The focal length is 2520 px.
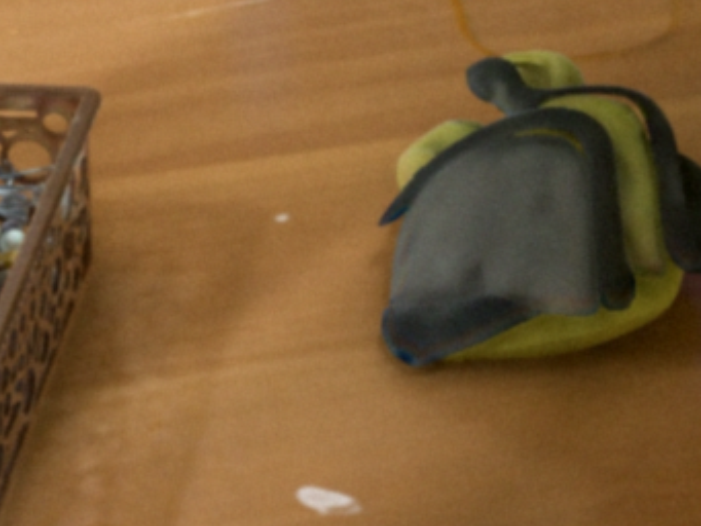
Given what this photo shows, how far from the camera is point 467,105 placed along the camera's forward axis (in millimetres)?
906

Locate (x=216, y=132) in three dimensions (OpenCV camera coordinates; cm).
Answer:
(-4.8, -4.7, 90.3)

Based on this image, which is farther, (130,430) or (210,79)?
(210,79)

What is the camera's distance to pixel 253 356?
0.806m

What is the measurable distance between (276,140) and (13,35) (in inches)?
5.06

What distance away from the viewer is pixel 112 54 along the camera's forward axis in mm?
947

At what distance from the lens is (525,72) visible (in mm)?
808

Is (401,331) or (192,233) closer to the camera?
(401,331)

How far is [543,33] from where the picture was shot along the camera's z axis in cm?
93.9

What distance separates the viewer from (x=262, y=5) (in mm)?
966

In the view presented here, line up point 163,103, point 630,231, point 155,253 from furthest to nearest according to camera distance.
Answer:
point 163,103, point 155,253, point 630,231

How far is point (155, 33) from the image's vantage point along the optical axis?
3.135ft

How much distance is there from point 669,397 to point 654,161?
0.075 m

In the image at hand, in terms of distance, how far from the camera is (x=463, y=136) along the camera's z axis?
81.2 centimetres

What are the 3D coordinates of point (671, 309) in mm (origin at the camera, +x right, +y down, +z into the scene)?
(103, 15, 811)

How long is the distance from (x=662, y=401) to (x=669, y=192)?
0.222 feet

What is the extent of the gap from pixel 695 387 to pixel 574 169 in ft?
0.259
